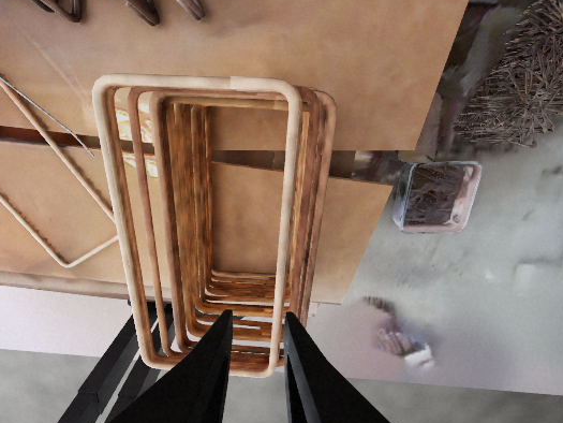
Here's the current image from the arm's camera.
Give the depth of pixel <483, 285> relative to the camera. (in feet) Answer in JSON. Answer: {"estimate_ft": 5.2}
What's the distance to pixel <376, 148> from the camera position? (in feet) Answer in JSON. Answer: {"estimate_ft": 0.9}
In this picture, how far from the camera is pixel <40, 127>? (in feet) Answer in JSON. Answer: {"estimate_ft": 0.8}
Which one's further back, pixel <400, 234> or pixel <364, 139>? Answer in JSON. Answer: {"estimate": "pixel <400, 234>"}
